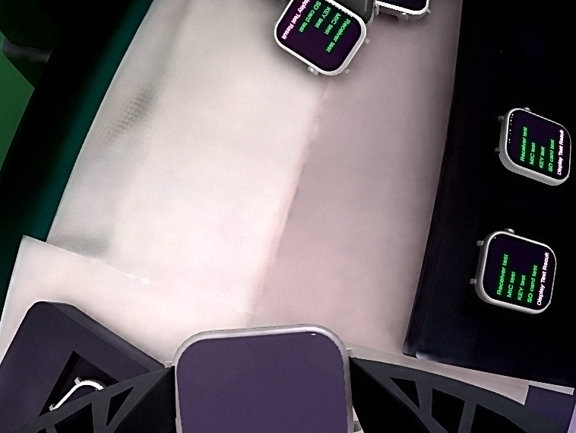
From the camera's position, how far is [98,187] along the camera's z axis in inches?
9.43

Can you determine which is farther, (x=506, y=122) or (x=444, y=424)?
(x=506, y=122)

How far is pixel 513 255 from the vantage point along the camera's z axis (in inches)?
8.73

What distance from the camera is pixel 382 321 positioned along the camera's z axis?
0.756ft

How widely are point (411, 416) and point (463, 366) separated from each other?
145mm

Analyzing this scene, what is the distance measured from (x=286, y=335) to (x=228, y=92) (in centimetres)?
17.0

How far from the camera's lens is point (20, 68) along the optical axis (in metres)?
0.422

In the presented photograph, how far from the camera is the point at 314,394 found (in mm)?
111

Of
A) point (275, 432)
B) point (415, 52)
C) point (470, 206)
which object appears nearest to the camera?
point (275, 432)

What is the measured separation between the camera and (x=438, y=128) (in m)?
0.253

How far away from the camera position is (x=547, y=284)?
22.0 cm

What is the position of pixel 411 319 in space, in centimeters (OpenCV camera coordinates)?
(6.1, 5.0, 22.7)

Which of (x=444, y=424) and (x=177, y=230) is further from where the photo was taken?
(x=177, y=230)

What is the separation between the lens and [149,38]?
262 millimetres

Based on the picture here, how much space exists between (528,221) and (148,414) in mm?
214

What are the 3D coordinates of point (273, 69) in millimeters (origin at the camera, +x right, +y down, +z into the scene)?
(-8, -80, 255)

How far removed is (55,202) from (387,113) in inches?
7.52
